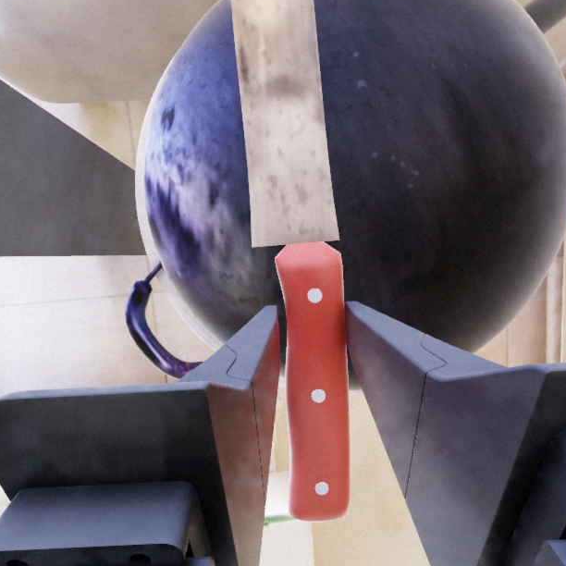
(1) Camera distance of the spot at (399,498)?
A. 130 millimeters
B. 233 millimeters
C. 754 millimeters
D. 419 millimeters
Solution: C.
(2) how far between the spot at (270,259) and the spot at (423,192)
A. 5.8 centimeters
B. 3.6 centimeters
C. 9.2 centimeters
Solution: C.
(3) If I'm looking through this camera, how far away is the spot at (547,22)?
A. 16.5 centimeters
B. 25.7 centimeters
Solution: B.
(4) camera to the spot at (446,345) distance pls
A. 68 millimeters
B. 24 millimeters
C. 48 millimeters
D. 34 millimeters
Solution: A.
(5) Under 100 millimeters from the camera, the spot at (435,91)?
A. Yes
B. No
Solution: B.
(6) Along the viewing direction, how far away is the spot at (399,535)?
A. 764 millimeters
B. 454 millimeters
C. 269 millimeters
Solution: A.
